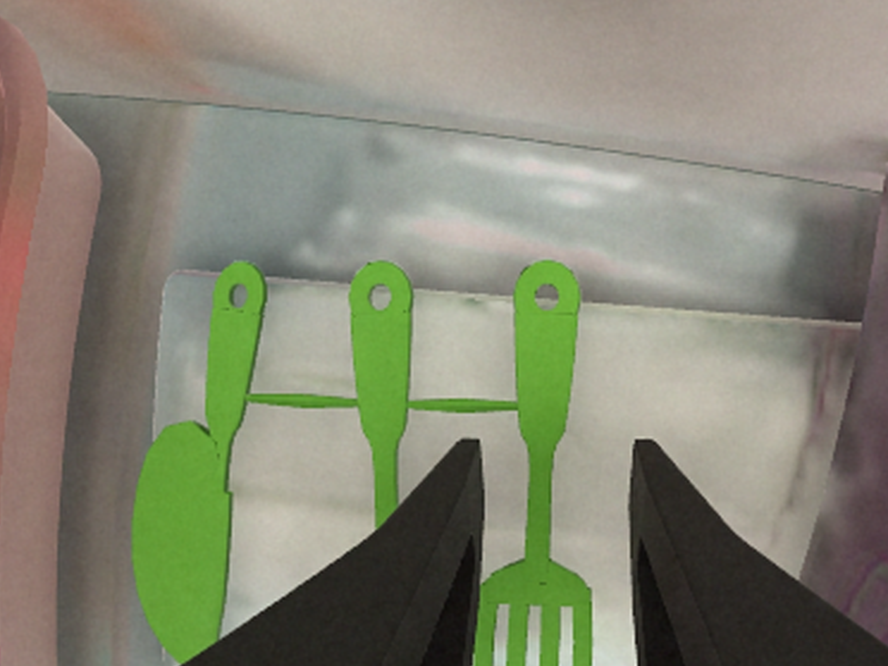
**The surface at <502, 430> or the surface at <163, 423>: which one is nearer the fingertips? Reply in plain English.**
That would be the surface at <502, 430>.

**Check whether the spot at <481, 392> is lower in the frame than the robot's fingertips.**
No.

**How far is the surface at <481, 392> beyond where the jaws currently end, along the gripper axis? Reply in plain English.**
About 15 mm along the axis.

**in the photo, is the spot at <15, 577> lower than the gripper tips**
Yes.

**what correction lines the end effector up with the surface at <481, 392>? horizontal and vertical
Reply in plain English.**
Move 13 mm to the left and 3 mm up.

